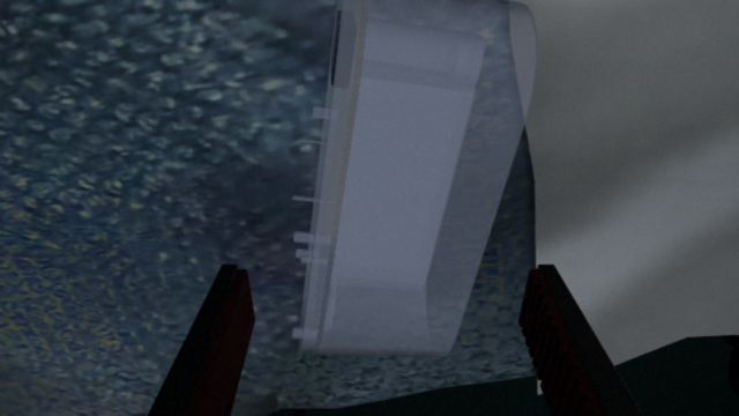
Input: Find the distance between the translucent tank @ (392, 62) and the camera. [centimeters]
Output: Roughly 15.9 centimetres.
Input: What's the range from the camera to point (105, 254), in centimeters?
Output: The depth is 27.2 centimetres.
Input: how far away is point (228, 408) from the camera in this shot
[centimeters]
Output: Around 13.0 centimetres.
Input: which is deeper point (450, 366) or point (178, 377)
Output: It's point (450, 366).
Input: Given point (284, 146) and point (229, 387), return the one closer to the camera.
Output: It looks like point (229, 387) is nearer.
